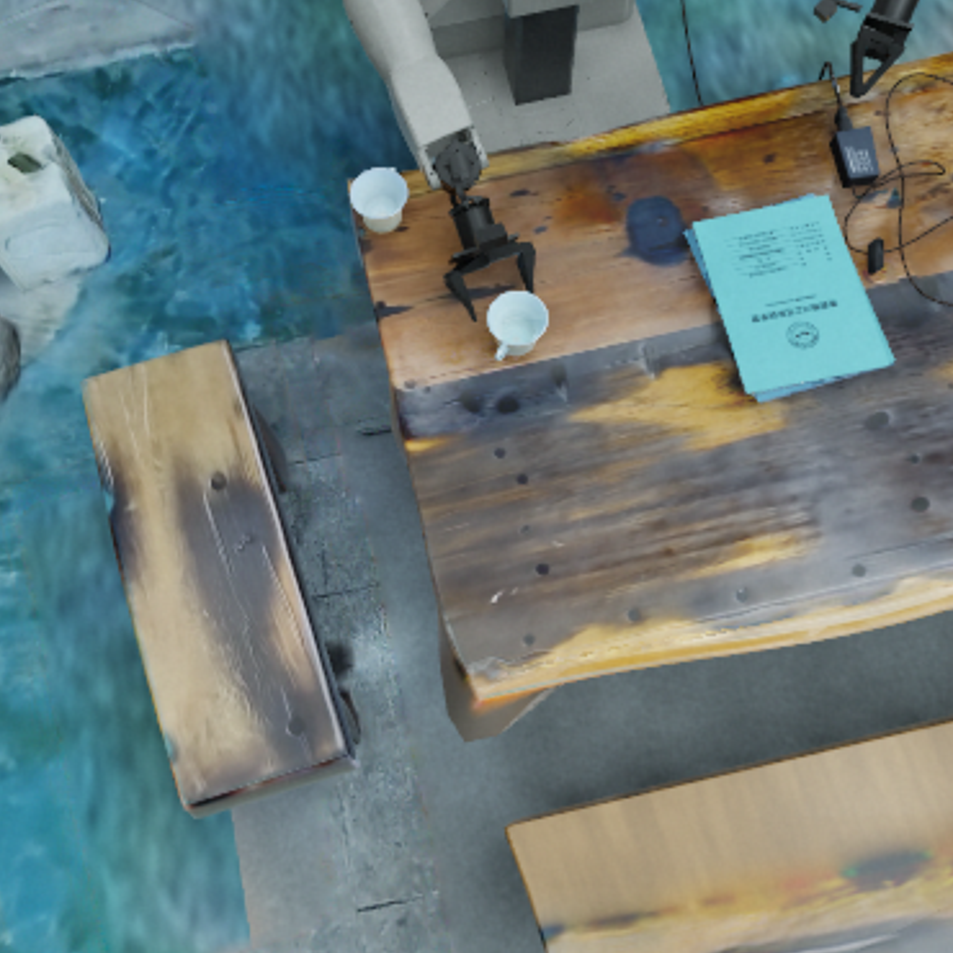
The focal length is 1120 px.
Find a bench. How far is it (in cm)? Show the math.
Position in the image: (279, 704)
Opposite edges: (161, 355), (275, 793)
Size in pixels = √((275 - 161)² + (793 - 355)²) = 453 px
True size ≈ 81.1 cm
Distance from the camera = focal length × true size / size in pixels = 1120 × 81.1 / 453 = 200.5 cm
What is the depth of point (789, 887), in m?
1.687
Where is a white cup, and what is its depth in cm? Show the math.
Position in the image: (529, 323)
Opposite edges: (511, 291), (525, 352)
Size in pixels = √((525 - 511)² + (352 - 291)²) = 63 px
True size ≈ 9.1 cm
Distance from the camera = focal length × true size / size in pixels = 1120 × 9.1 / 63 = 161.8 cm
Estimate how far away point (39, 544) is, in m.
2.359
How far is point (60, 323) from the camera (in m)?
2.534
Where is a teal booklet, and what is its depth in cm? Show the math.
Position in the image: (761, 294)
Opposite edges: (721, 316), (854, 273)
Size in pixels = √((854 - 721)² + (316 - 273)²) = 140 px
True size ≈ 21.2 cm
Distance from the camera = focal length × true size / size in pixels = 1120 × 21.2 / 140 = 169.6 cm
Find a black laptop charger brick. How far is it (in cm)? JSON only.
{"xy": [856, 150], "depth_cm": 173.0}
